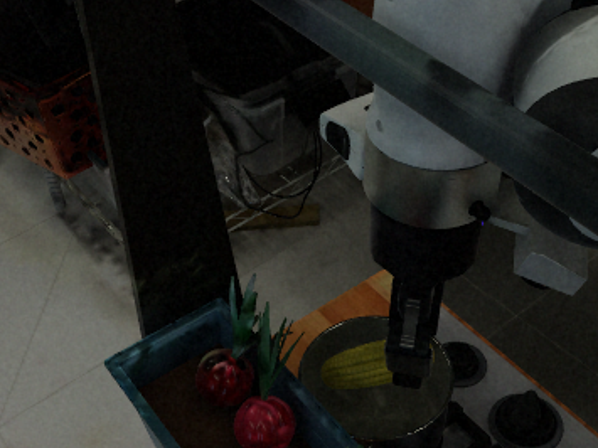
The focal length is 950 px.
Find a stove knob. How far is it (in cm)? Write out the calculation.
Pixel: (536, 416)
Endpoints: (505, 399), (545, 443)
Size in pixels = sqrt((545 - 505)**2 + (443 - 399)**2) = 59 px
Physical size ~ 4.7 cm
Distance from the camera = focal length * physical size / size in pixels = 950 * 4.7 / 59 = 75.7 cm
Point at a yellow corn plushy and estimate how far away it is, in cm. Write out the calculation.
Pixel: (347, 364)
Endpoints: (351, 348), (359, 388)
Size in pixels = sqrt((359 - 351)**2 + (388 - 348)**2) = 41 px
Physical size ~ 3.1 cm
Distance from the camera = focal length * physical size / size in pixels = 950 * 3.1 / 41 = 71.8 cm
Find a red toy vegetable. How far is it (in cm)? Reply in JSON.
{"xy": [231, 384], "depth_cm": 65.6}
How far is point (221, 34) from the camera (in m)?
1.81
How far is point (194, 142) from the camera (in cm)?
63.2
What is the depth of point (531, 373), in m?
1.54
